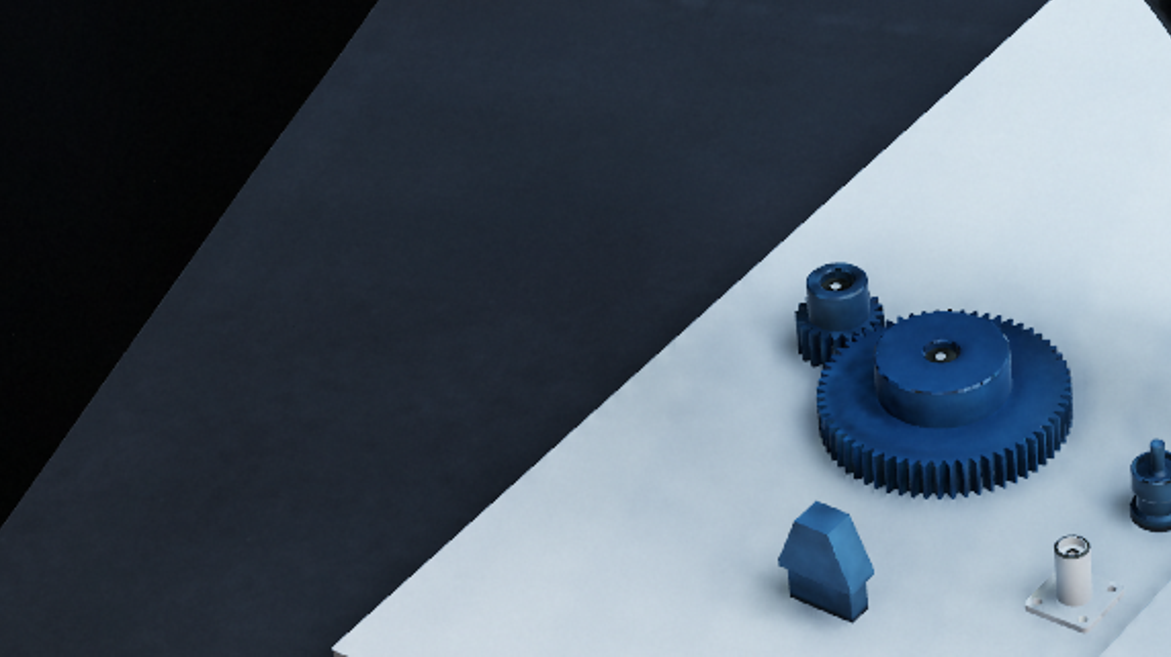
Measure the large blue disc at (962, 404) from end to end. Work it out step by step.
Physical size ~ 6.1 cm
Edges: (817, 404), (1072, 404)
Size in pixels = 1072 - 817 = 255 px
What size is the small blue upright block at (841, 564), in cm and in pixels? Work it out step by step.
Physical size ~ 2.1 cm
Edges: (786, 542), (871, 577)
Size in pixels = sqrt((871 - 786)**2 + (577 - 542)**2) = 92 px
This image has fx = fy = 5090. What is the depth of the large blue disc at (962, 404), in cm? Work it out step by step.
Depth = focal length * physical size / size in pixels = 5090 * 6.1 / 255 = 121.8 cm
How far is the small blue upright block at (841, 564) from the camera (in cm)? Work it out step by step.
Depth = focal length * physical size / size in pixels = 5090 * 2.1 / 92 = 116.2 cm
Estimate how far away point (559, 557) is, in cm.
120.1
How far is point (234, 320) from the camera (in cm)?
130.0
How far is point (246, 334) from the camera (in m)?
1.294
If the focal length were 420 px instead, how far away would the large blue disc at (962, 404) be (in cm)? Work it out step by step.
Depth = focal length * physical size / size in pixels = 420 * 6.1 / 255 = 10.0 cm
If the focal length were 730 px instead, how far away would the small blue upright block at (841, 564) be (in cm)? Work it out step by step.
Depth = focal length * physical size / size in pixels = 730 * 2.1 / 92 = 16.7 cm
